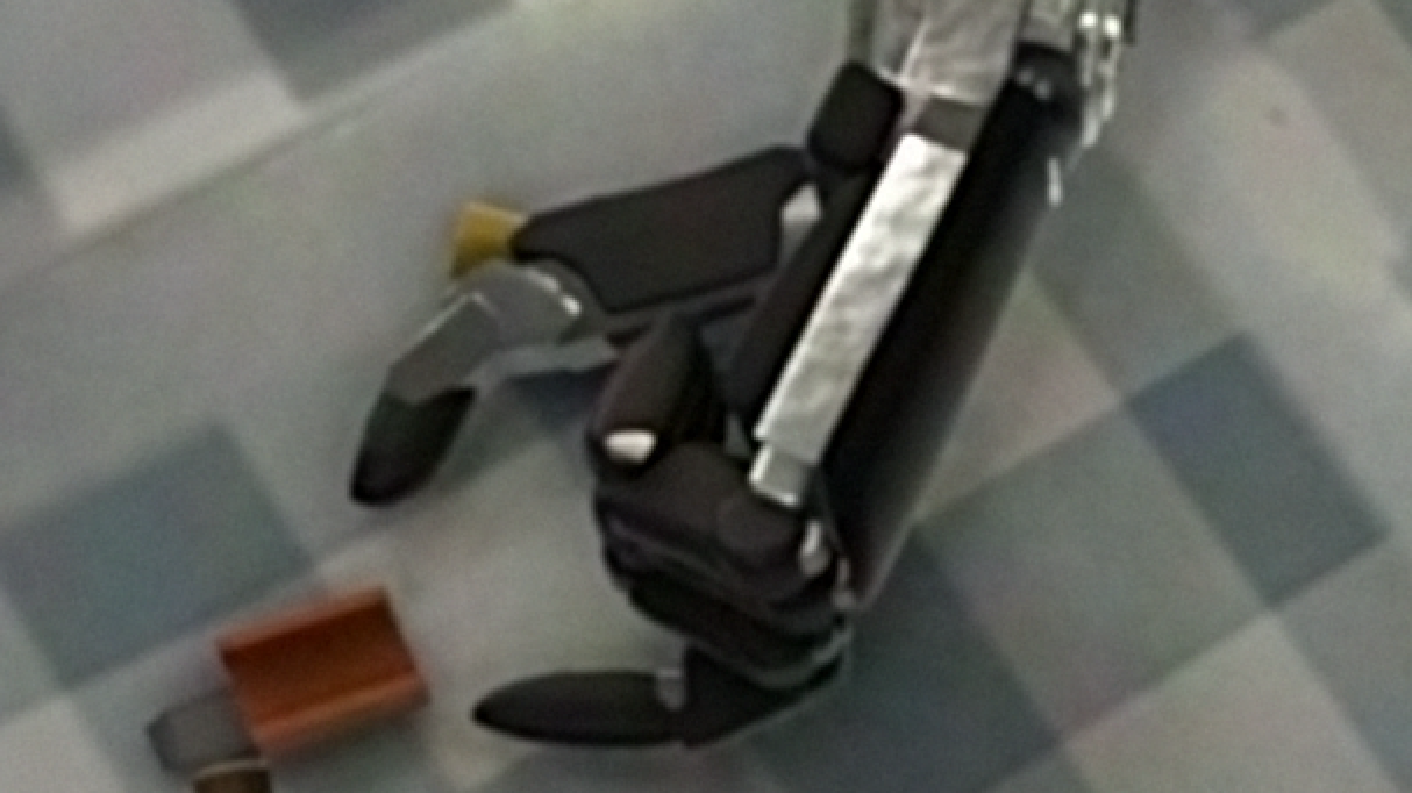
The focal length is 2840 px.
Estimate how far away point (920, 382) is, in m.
0.493
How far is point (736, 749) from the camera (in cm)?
56.4
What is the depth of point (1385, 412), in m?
0.610
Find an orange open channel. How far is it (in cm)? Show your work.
Location: (364, 675)
Opposite edges: (148, 740), (404, 638)
Apparent size = sqrt((404 - 148)^2 + (740 - 638)^2) = 276 px
Real size ≈ 5.2 cm
Depth = focal length * real size / apparent size = 2840 * 5.2 / 276 = 53.5 cm
